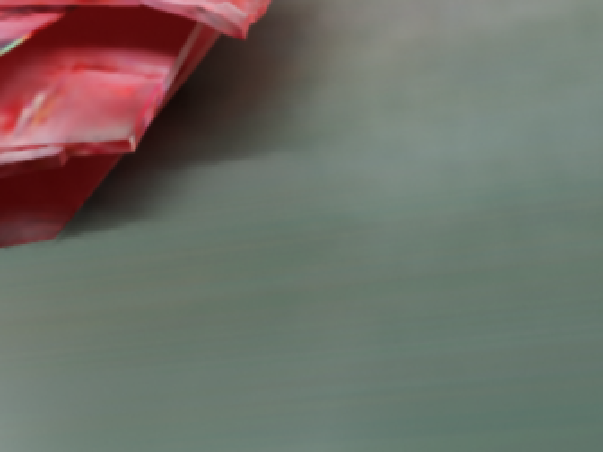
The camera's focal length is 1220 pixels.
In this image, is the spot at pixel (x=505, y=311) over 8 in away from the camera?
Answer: No.
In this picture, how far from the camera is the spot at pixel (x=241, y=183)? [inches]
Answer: 7.4 in.
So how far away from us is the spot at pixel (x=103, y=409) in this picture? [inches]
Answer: 5.0 in.
